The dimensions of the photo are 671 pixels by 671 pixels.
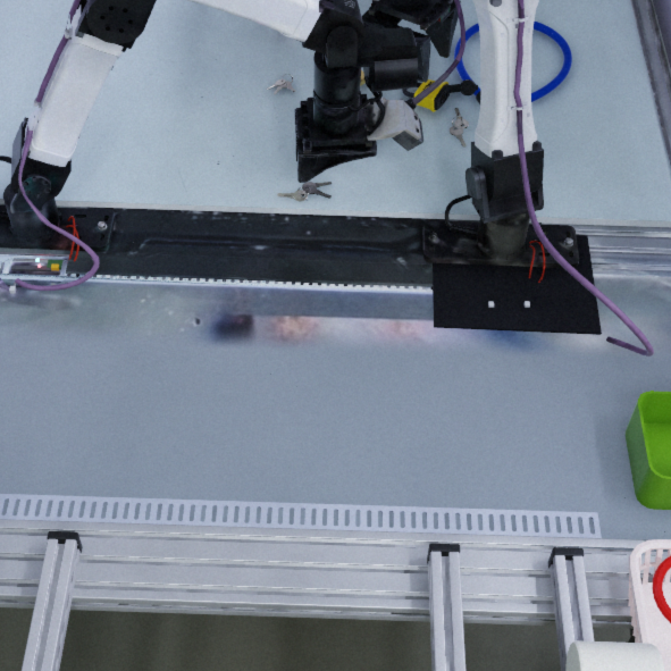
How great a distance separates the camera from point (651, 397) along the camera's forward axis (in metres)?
1.26

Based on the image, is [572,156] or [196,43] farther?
[196,43]

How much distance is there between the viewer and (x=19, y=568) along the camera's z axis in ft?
3.82

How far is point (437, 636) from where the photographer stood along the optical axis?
1.10 metres

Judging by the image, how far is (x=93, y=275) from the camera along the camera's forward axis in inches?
57.22

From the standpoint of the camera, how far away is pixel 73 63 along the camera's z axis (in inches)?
49.65

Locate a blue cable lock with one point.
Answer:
(551, 31)

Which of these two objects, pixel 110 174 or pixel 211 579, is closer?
pixel 211 579

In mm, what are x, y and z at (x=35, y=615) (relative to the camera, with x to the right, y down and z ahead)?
(-296, 277, 1099)

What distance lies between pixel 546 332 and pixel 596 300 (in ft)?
0.28

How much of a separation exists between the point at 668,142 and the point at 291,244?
59.2cm

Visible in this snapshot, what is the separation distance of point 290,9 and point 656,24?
0.88 metres

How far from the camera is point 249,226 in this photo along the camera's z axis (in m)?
1.50

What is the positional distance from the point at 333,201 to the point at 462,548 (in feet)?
1.79

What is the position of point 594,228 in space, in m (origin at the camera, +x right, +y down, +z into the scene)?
(0.344, -0.142, 1.507)

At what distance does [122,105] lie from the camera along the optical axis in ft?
5.42

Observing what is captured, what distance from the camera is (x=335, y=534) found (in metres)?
1.20
